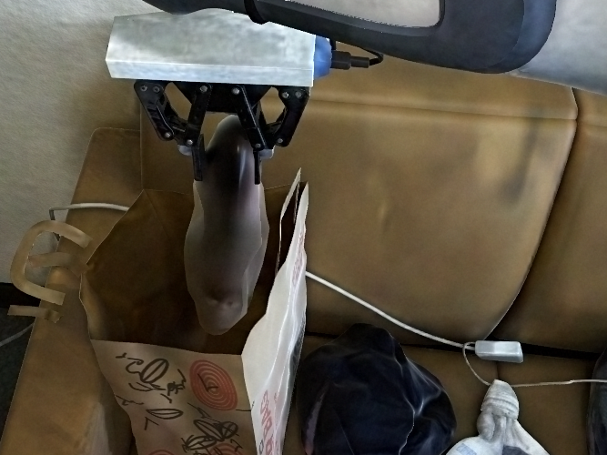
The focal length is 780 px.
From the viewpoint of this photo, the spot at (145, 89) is 0.60 meters away.
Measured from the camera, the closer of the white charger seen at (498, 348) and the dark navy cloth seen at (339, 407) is the dark navy cloth.
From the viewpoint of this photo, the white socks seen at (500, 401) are 1.22 meters away.
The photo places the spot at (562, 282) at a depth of 1.18 meters.
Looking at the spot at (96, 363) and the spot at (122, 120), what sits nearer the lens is the spot at (96, 363).
